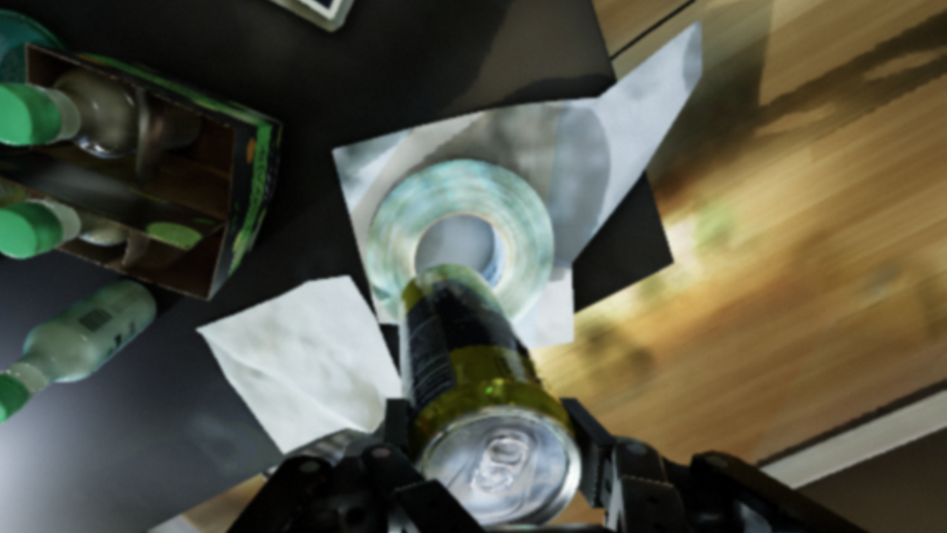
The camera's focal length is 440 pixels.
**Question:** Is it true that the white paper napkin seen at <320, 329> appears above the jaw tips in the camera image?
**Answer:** Yes.

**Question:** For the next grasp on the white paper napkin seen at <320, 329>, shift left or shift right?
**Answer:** Left.

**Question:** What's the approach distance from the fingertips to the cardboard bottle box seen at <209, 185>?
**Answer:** 18.5 centimeters.

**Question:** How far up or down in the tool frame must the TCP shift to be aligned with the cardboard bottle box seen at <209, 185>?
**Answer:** Up: 9.7 centimeters.

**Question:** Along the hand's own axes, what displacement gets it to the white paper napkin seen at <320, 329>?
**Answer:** Left: 10.6 centimeters, down: 3.2 centimeters, forward: 26.1 centimeters.

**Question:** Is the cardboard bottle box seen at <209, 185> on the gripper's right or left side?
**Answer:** Left.

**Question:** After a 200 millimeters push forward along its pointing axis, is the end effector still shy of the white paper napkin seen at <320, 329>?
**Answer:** Yes.

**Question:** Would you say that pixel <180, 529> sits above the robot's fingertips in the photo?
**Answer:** No.

